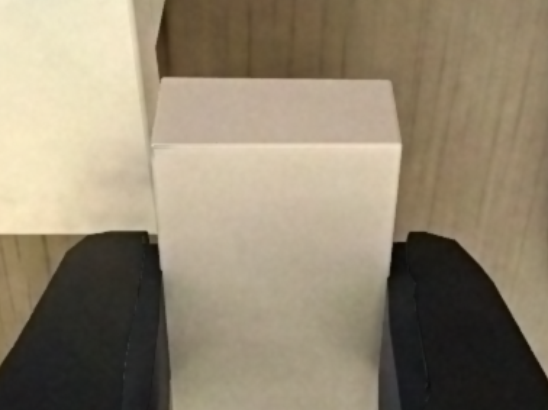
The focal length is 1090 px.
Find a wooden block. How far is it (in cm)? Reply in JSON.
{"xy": [266, 345], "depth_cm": 15.1}
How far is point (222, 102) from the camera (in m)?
0.135
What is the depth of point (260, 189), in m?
0.133
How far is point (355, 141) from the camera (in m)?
0.129
